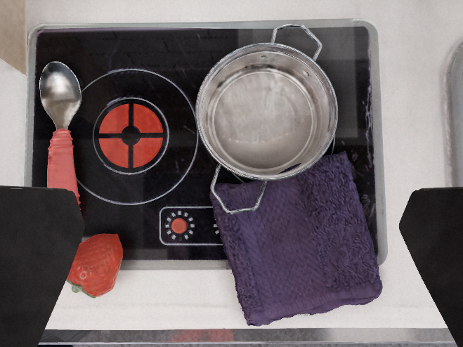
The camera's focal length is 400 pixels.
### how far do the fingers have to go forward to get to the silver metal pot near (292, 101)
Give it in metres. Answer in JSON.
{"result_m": 0.213}

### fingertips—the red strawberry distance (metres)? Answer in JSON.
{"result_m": 0.207}

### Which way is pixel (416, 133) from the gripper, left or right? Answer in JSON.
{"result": "right"}

